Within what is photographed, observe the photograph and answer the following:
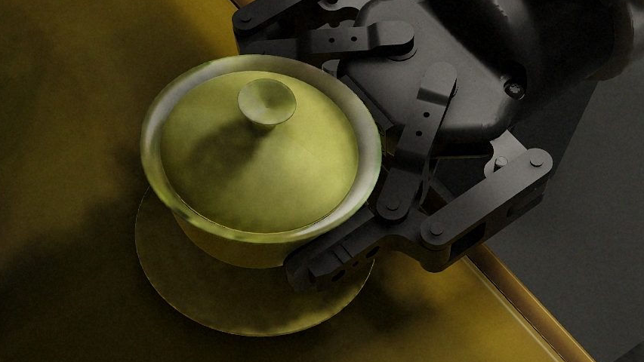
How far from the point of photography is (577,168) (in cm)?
137.6

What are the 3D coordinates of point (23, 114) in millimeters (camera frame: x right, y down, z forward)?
(-134, -30, 449)

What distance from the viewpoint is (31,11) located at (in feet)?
1.60

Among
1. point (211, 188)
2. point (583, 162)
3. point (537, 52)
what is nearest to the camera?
point (211, 188)

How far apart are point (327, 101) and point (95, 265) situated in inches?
4.55

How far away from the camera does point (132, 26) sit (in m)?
0.49

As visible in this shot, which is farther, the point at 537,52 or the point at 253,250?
the point at 537,52

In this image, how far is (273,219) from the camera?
35.4 centimetres

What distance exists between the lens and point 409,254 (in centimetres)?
38.1

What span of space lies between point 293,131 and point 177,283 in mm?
77

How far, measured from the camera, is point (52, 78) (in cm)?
46.4

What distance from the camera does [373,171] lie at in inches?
14.53

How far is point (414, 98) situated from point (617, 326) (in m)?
0.92

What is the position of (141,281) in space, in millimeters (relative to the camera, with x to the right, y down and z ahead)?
(-73, 41, 403)

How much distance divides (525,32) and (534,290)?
900 mm

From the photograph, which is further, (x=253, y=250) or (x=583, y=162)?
(x=583, y=162)

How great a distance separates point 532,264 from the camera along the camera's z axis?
4.167 ft
